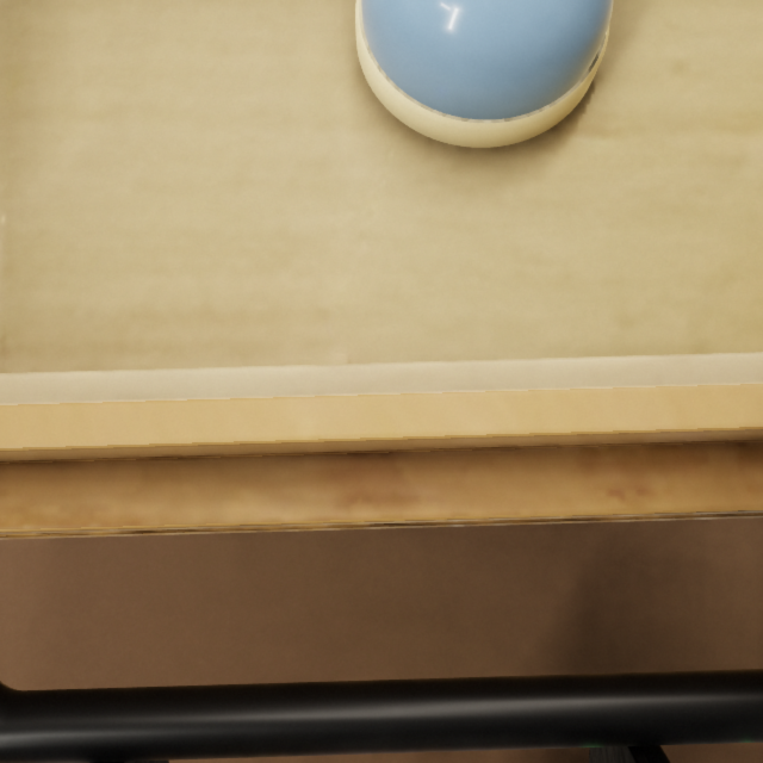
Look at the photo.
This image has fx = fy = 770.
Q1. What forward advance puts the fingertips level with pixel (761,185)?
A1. That'd be 2.0 inches.

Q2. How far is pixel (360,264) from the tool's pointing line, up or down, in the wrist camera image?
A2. Roughly 3.7 inches up.

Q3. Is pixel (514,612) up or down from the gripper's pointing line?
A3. Move the gripper down.

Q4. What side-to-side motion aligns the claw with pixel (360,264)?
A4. It's 0.2 inches to the left.

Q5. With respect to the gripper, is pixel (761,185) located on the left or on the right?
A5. For pixel (761,185), it's right.

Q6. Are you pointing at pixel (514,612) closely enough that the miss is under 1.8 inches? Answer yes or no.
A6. no

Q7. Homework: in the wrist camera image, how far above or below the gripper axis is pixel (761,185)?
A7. Around 4.5 inches up, I think.

